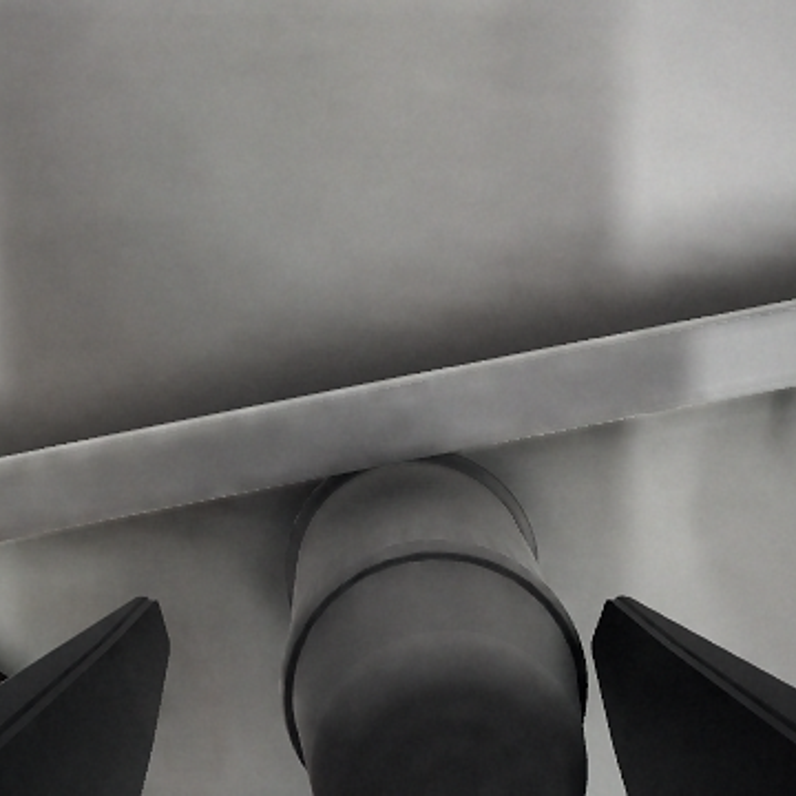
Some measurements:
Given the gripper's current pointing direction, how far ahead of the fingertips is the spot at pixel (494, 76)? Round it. 9 cm
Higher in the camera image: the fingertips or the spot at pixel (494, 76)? the spot at pixel (494, 76)
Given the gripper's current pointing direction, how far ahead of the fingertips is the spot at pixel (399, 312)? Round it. 6 cm
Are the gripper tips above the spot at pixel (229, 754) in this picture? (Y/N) Y
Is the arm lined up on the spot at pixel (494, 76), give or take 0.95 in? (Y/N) N
